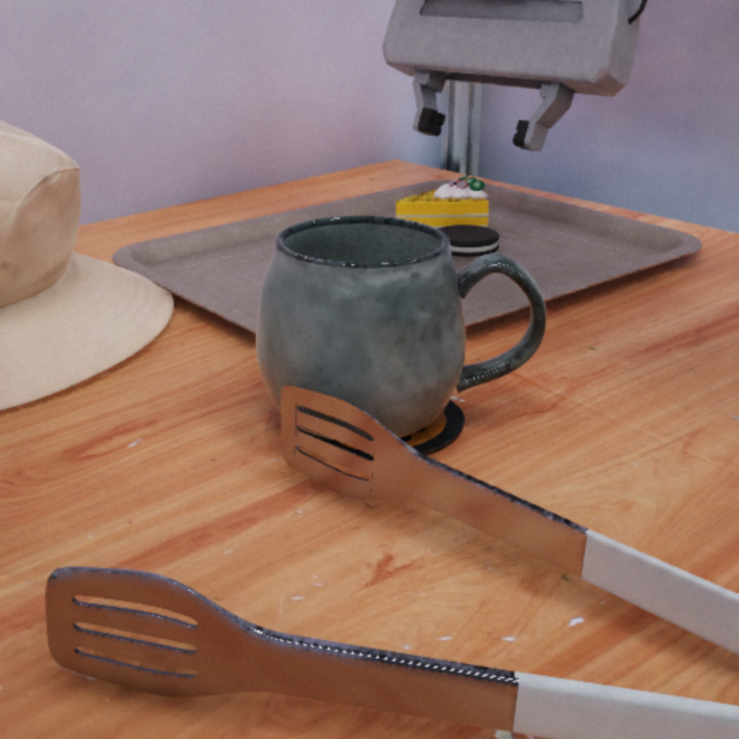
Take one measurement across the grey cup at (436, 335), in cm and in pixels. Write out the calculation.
Physical span ≈ 12.8 cm
Endpoints: (260, 297), (532, 356)
Apparent span = sqrt((532 - 260)^2 + (356 - 297)^2) = 278 px
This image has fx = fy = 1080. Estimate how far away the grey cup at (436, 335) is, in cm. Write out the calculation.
Depth = focal length * physical span / apparent span = 1080 * 12.8 / 278 = 49.7 cm
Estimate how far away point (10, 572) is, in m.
0.408
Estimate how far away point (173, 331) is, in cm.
64.0
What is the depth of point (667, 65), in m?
0.923
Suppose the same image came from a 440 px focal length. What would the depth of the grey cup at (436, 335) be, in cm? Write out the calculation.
Depth = focal length * physical span / apparent span = 440 * 12.8 / 278 = 20.3 cm
